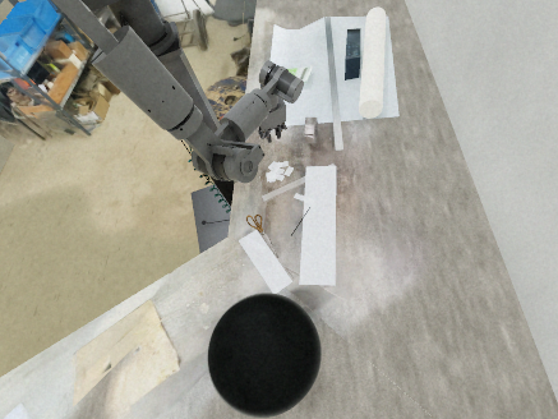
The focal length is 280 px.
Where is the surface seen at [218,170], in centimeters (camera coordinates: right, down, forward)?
(-11.7, -7.2, 55.9)

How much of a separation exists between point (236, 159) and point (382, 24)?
1.201 meters

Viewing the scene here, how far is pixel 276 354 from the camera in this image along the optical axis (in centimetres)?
66.5

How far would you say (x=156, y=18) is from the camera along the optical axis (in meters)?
0.799

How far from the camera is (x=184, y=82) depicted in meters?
0.906

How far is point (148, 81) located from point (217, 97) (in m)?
1.457

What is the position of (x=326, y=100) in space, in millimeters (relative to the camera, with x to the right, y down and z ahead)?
(210, -471, 1271)

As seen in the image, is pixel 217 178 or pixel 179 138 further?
pixel 217 178

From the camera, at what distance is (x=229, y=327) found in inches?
28.69

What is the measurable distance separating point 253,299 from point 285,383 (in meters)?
0.234

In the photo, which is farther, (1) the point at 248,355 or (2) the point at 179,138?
(1) the point at 248,355

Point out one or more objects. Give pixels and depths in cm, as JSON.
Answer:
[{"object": "long steel ruler", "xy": [328, 38], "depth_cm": 147.5}, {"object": "flat white rectangular sheet", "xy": [276, 277], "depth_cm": 90.3}, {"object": "long cream-white cylinder", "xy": [373, 77], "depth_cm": 115.2}, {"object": "wide white strip", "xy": [316, 270], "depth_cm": 88.9}, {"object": "black disc", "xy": [257, 365], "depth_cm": 66.1}]

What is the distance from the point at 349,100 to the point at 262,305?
0.955 meters

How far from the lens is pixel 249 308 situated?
0.749 metres

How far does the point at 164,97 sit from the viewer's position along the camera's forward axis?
1.463 feet

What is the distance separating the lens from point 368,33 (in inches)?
51.61

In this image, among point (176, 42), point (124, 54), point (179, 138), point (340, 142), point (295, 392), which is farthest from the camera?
point (340, 142)

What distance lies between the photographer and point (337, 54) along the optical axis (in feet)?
4.627
